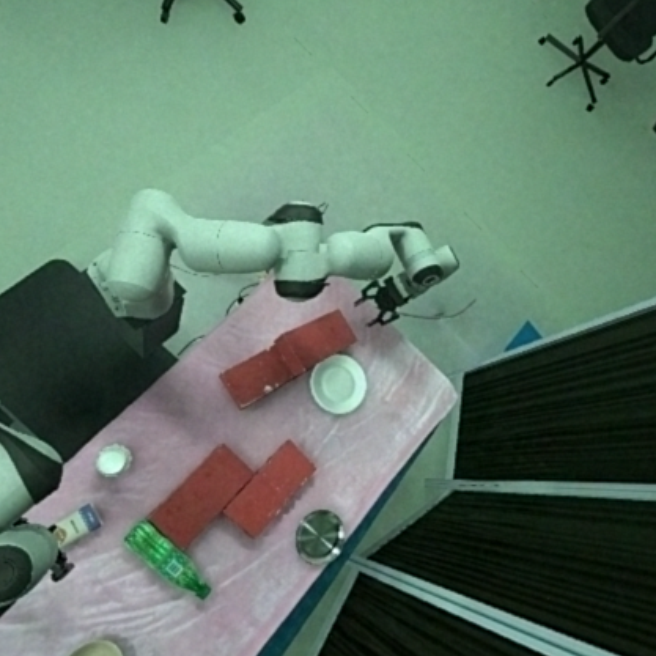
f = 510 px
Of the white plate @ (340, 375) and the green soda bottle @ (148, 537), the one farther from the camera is the white plate.
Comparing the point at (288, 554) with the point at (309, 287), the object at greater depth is the point at (288, 554).
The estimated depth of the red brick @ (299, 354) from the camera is 141 cm.
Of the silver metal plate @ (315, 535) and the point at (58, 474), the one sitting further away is the silver metal plate @ (315, 535).
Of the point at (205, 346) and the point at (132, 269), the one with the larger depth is the point at (205, 346).
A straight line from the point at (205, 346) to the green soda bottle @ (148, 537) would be 49 cm long.
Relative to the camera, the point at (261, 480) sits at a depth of 136 cm.
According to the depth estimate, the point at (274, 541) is 138 cm from the camera.
